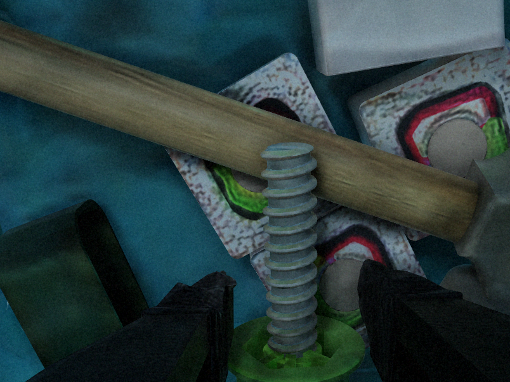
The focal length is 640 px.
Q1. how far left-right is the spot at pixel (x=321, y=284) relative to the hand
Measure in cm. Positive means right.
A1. +0.8

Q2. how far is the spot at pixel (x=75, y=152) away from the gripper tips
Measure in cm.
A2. 7.3

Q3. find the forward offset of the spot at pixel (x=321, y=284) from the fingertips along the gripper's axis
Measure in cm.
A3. 1.0

